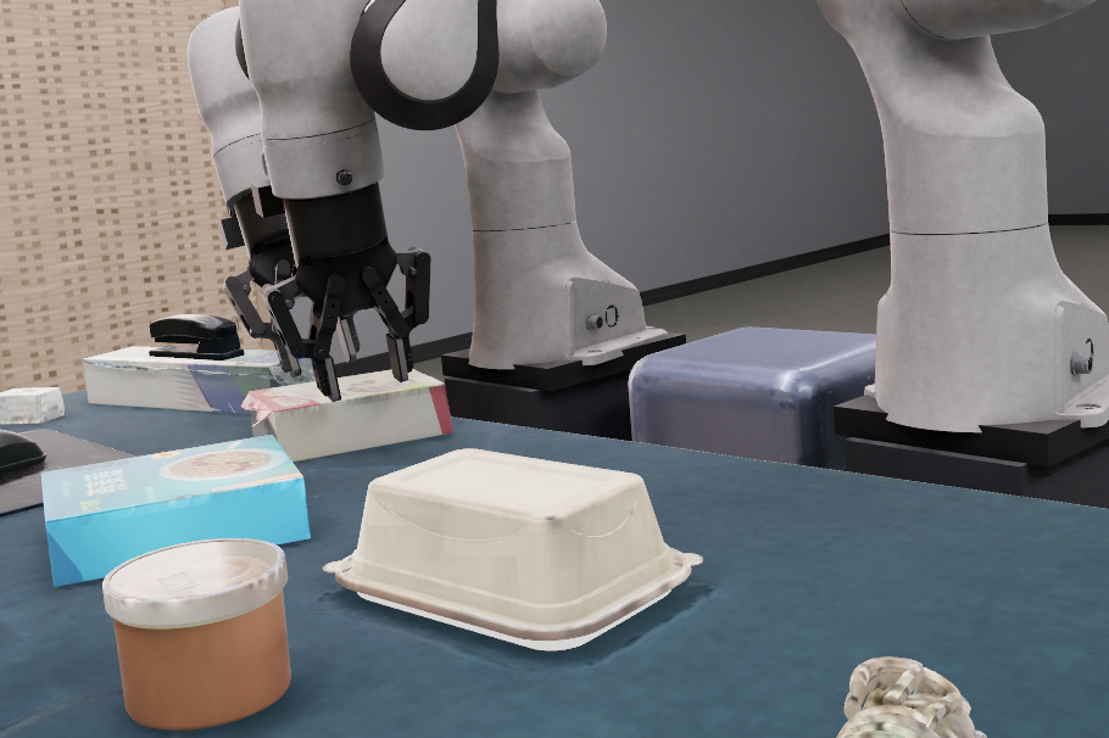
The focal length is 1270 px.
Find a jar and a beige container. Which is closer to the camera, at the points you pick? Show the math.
Jar: at (190, 665), depth ~ 56.5 cm
Beige container: at (483, 559), depth ~ 65.0 cm
Compare the depths: 56.5 < 65.0
Closer to the camera: jar
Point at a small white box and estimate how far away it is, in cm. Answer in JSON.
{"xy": [15, 403], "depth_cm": 129.7}
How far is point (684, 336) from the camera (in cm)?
136.8
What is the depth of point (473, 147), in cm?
129.4
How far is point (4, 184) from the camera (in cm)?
175.7
